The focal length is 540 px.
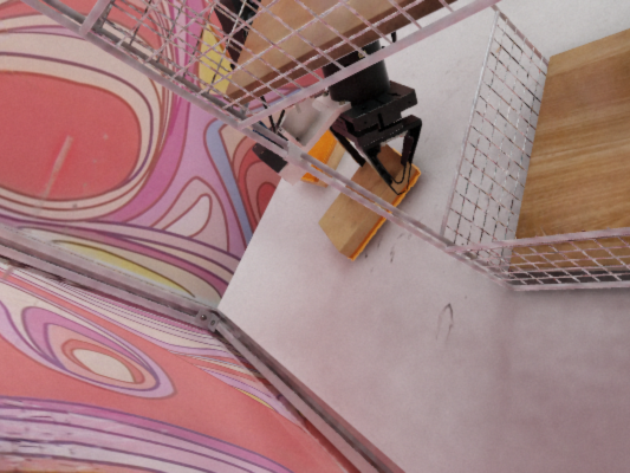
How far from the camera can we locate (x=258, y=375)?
683mm

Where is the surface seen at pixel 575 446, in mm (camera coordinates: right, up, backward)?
(153, -123, -312)

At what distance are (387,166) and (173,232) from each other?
37.1cm

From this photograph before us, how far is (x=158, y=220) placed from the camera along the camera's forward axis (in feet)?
2.52

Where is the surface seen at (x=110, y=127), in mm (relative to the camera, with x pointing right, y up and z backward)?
(-263, 141, -711)

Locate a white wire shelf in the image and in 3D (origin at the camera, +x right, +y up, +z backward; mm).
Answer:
(615,124), at (206, 77, -364)

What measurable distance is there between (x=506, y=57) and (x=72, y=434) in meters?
0.47

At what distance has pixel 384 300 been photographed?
1.619 feet

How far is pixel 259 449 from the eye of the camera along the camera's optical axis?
449 mm

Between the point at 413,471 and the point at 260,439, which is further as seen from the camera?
the point at 260,439

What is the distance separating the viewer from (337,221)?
56.7cm

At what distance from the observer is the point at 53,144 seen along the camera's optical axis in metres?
0.69

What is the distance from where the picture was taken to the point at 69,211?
2.329 ft

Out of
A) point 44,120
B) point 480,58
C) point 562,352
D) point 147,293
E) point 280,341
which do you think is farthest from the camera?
point 147,293

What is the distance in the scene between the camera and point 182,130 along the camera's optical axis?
29.77 inches

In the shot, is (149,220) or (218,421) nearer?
(218,421)

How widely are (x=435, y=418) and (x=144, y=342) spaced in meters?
0.35

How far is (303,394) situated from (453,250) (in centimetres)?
30.4
